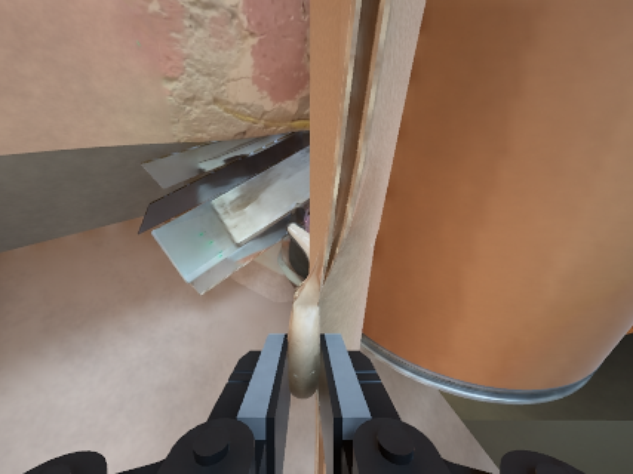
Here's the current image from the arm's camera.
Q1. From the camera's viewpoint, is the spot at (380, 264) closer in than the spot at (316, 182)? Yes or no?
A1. yes

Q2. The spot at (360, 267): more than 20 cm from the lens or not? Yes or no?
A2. no

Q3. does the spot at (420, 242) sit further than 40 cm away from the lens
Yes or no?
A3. no

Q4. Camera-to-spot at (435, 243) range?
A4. 22.4 cm

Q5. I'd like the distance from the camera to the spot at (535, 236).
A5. 19.2 cm

